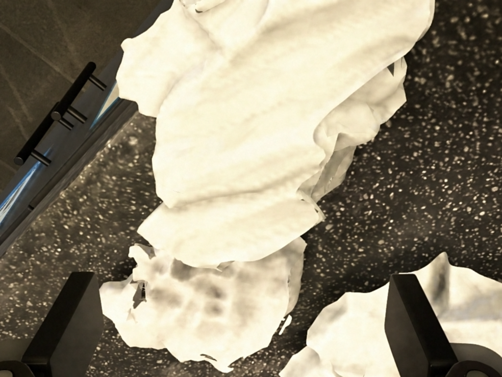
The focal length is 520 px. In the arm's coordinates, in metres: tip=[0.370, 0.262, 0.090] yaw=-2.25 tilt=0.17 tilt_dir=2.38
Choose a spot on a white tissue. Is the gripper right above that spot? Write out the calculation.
White tissue: pixel (279, 66)
Where the gripper would land: (246, 193)
Gap right in the image ≈ 0.012 m
Gap up in the image ≈ 0.043 m
Image right, in the arm's axes = (cos(yaw), sin(yaw)) = (cos(-2.25), sin(-2.25)) = (-0.628, -0.778)
Image up, in the arm's axes = (-sin(yaw), cos(yaw)) = (0.778, -0.628)
Move = gap right * image right + gap up * image up = 0.012 * (-0.628, -0.778) + 0.043 * (0.778, -0.628) = (0.026, -0.036) m
Goal = tip + move = (0.370, 0.262) + (0.026, -0.036) = (0.396, 0.226) m
Length of the move = sqrt(0.026^2 + (-0.036)^2) = 0.044 m
Lined up (within 0.02 m)? 0.044 >= 0.02, so no
